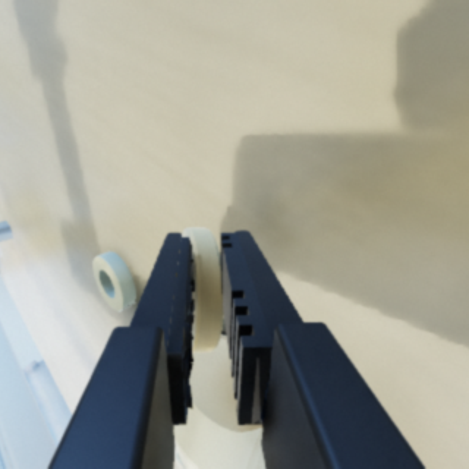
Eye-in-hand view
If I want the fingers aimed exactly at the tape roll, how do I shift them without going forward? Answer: left 6.1cm, then down 7.2cm
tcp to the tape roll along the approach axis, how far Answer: 10.4cm
